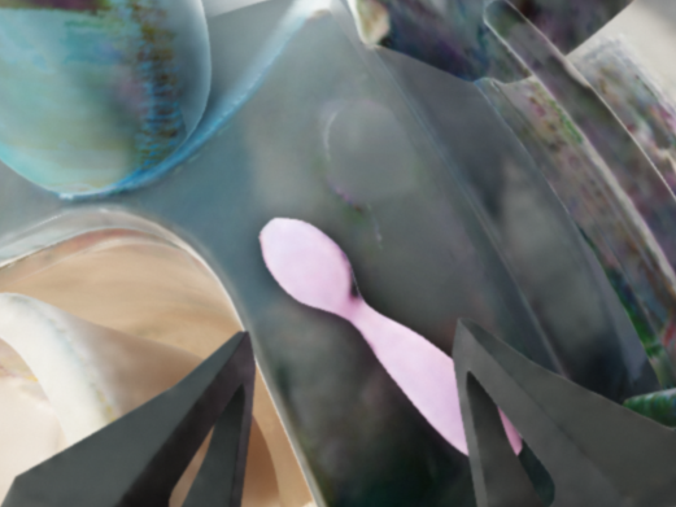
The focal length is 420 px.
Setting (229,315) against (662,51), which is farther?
(229,315)

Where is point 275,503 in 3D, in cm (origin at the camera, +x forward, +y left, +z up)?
(21.3, 3.5, -14.5)

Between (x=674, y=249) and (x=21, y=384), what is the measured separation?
347 millimetres

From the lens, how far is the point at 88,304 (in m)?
0.224

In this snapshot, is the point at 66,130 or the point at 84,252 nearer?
the point at 66,130

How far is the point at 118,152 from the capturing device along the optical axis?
0.460ft

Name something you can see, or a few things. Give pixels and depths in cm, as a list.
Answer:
- purple spoon (328, 269): 14.5 cm

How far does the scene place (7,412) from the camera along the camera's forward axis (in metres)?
0.222

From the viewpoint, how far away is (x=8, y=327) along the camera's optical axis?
137 millimetres

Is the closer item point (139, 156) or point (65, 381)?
point (65, 381)

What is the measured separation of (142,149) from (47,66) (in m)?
0.054

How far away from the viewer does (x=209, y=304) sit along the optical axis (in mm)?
260

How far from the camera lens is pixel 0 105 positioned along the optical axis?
0.100 meters

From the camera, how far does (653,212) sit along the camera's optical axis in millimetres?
73

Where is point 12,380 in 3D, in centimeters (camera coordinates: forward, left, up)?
(22.2, 22.2, -9.3)

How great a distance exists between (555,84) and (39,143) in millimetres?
162

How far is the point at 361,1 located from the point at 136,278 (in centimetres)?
18.4

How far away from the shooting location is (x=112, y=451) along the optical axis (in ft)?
0.179
